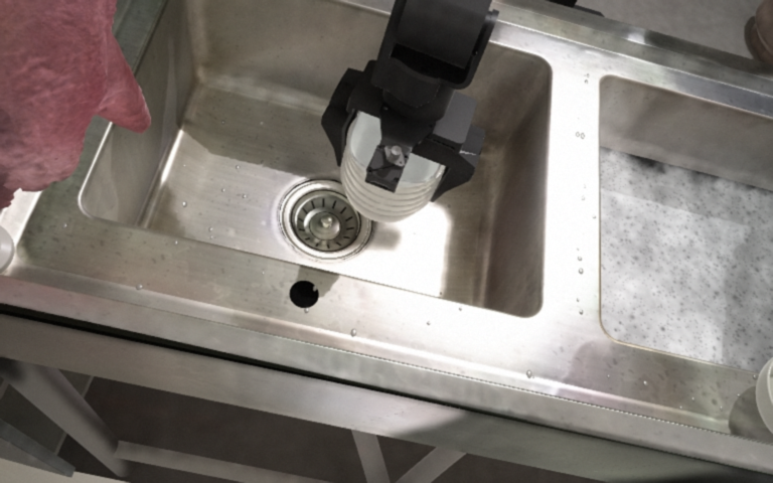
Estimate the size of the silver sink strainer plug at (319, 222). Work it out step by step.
Real size: about 7.8 cm
Opposite edges: (293, 222), (358, 222)
Apparent size = 358 - 293 = 65 px
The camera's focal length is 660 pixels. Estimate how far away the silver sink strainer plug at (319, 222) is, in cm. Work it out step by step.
Distance from the camera = focal length * real size / apparent size = 660 * 7.8 / 65 = 79.2 cm
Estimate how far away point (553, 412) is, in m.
0.40
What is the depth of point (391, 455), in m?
1.22
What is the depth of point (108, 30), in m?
0.33
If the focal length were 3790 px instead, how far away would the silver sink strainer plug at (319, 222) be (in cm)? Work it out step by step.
Distance from the camera = focal length * real size / apparent size = 3790 * 7.8 / 65 = 454.8 cm
